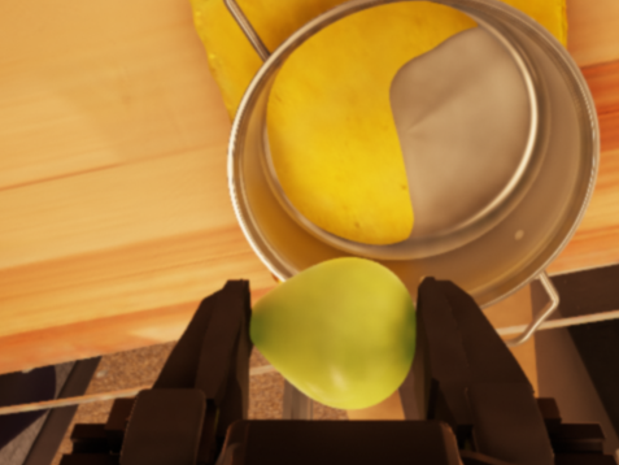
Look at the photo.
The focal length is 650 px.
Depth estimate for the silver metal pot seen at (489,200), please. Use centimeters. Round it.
21
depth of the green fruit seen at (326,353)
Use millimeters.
136
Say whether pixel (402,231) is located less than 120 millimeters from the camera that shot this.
no
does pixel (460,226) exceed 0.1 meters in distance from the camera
yes
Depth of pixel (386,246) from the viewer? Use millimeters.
219
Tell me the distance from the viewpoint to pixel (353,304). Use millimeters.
137
